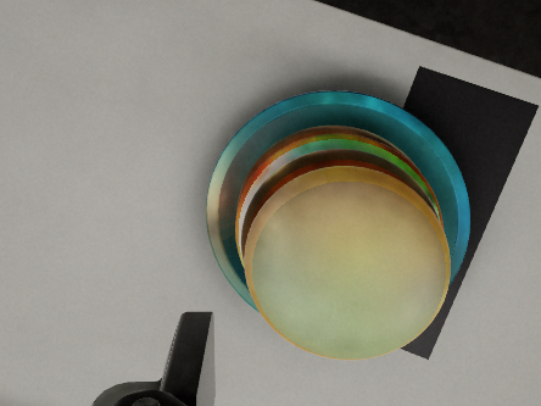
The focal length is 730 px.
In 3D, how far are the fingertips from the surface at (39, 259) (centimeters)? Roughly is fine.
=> 17 cm
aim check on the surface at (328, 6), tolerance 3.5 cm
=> No
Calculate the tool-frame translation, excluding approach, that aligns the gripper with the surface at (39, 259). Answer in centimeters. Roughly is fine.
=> 13 cm left and 3 cm down
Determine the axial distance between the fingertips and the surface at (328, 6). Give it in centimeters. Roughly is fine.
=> 11 cm
